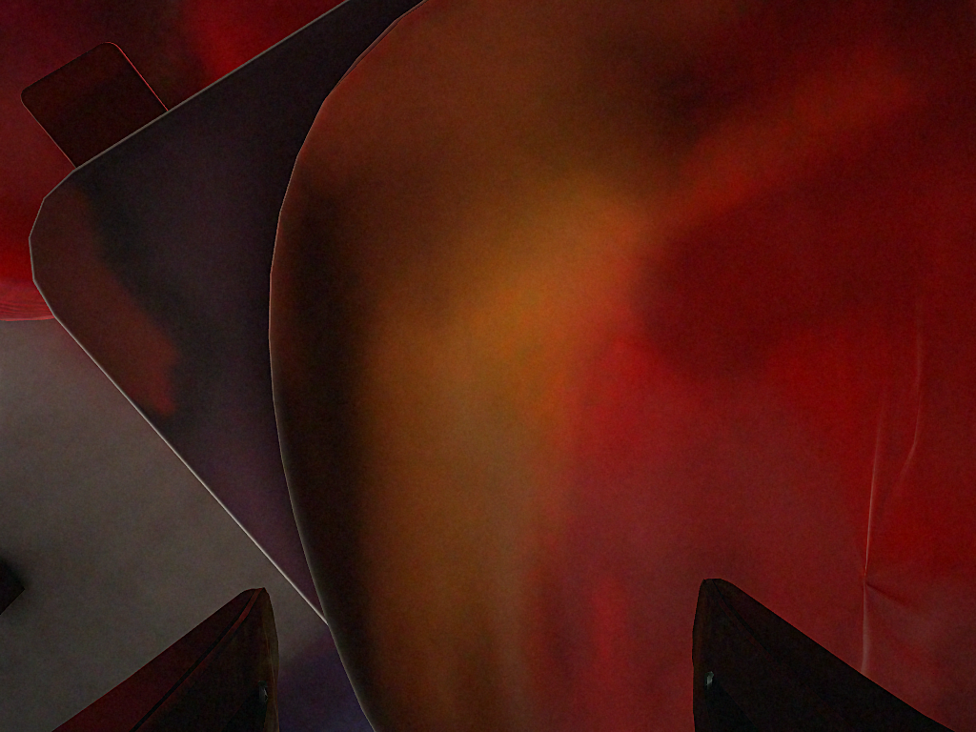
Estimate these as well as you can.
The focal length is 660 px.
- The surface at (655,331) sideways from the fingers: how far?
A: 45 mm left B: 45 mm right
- B: 45 mm right
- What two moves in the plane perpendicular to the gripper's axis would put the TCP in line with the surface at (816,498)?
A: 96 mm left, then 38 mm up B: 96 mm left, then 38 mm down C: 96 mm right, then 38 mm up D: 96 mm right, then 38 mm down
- D: 96 mm right, then 38 mm down
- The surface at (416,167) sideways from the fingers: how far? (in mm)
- 13 mm left
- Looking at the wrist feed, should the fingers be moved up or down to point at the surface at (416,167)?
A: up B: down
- A: up
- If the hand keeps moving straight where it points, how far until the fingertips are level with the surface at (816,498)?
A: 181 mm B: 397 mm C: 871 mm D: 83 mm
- D: 83 mm
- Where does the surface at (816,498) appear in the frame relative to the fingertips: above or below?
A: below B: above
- B: above
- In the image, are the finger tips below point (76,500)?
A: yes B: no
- A: yes
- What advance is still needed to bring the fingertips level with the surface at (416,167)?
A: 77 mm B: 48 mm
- A: 77 mm
